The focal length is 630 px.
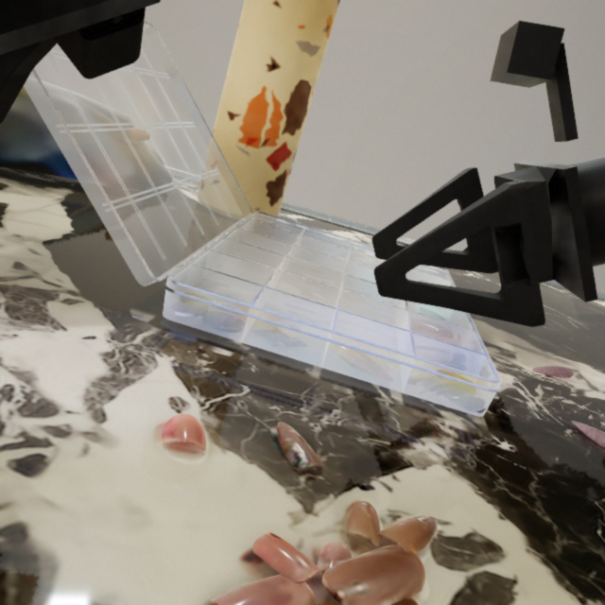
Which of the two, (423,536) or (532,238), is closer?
(423,536)

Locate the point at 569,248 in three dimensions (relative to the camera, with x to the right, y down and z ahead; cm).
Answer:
(13.2, -2.7, 31.1)

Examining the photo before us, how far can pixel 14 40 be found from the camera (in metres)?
0.139

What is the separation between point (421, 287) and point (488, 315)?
3.4cm

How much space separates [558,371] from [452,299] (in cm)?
7.2

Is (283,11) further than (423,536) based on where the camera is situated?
Yes

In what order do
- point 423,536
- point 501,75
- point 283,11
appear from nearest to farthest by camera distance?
1. point 423,536
2. point 501,75
3. point 283,11

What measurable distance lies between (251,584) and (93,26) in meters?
0.137

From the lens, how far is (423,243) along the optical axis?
0.304 meters

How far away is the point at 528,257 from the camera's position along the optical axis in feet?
0.936

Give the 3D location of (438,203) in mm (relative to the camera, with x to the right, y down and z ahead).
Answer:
(85, -62, 394)

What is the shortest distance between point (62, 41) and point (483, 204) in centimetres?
19.1

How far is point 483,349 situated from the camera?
272 mm

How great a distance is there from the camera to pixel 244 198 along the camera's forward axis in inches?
16.81

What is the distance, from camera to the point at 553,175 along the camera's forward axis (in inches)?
12.20

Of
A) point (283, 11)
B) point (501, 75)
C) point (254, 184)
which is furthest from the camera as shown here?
point (254, 184)

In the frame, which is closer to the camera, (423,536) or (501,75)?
(423,536)

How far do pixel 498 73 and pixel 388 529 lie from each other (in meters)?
0.262

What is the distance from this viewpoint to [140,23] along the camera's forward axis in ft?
0.540

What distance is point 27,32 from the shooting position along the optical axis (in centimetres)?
13.9

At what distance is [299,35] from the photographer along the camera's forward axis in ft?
1.414

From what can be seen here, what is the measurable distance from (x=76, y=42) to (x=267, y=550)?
5.23 inches

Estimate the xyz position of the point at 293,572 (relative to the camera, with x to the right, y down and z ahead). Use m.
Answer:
(-0.002, 0.056, 0.130)
